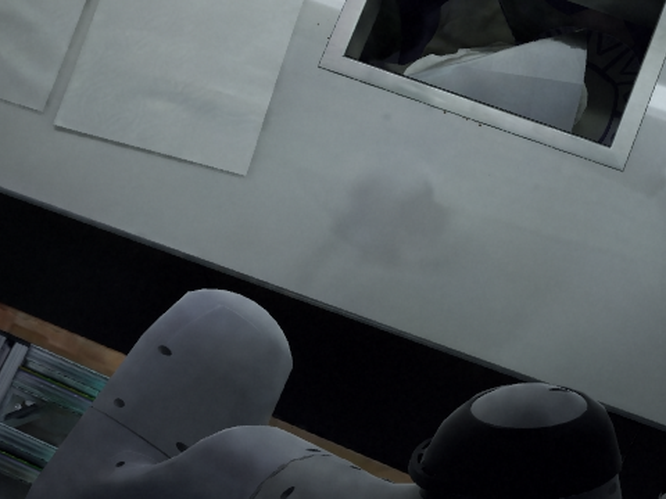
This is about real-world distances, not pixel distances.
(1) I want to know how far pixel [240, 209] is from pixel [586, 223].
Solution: 0.30 m
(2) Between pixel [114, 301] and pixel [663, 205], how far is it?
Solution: 0.69 m
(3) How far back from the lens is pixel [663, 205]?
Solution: 1.69 m
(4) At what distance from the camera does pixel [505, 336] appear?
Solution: 1.66 m
